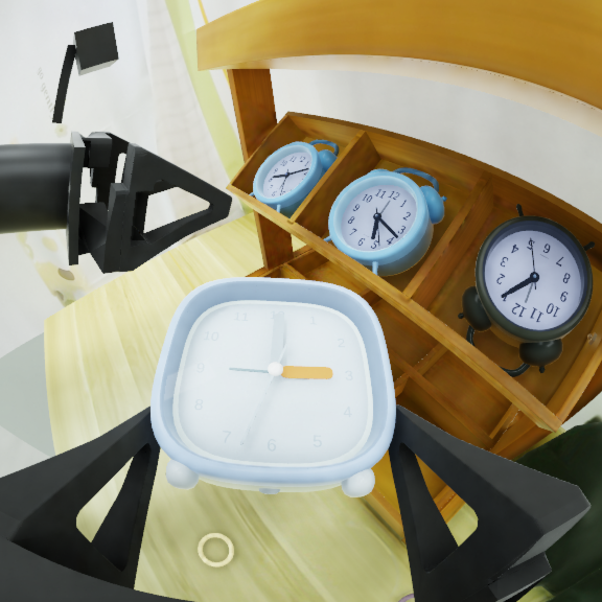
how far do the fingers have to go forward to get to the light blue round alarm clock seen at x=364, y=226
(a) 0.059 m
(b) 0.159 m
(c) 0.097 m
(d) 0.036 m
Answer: (b) 0.159 m
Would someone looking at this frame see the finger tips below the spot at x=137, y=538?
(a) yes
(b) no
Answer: (b) no
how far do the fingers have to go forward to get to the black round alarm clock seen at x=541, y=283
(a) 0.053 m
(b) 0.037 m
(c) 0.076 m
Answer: (a) 0.053 m
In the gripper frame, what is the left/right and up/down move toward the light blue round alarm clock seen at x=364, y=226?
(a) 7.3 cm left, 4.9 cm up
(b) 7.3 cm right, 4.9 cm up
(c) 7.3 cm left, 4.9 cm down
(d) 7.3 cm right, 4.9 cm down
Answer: (b) 7.3 cm right, 4.9 cm up
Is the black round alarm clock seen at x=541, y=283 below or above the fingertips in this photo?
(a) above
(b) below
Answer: (a) above
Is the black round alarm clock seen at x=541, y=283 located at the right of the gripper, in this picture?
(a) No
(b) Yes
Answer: (b) Yes
